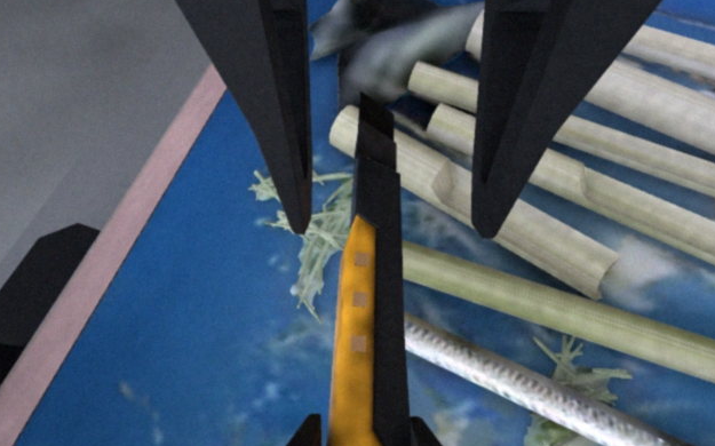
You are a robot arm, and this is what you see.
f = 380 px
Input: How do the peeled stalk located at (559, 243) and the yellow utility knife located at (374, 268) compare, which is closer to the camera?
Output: The yellow utility knife.
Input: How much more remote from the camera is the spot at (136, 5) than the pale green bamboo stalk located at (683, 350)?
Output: 138.0cm.
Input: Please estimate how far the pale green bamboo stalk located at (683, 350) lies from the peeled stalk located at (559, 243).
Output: 7.6cm.
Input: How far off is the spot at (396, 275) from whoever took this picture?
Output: 11.3cm.
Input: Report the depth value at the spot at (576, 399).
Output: 18.0cm.
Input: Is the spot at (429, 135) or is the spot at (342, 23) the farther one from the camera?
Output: The spot at (342, 23).
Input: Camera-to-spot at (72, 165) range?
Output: 123.9cm.
